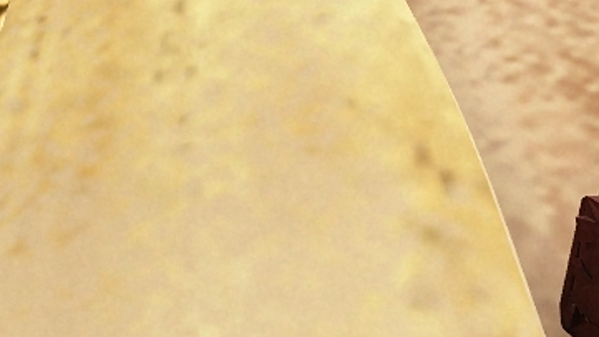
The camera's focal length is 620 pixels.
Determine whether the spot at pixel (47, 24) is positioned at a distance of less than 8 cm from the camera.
No
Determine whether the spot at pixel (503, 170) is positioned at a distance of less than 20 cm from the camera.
Yes
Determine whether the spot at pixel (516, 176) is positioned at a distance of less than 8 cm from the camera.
No
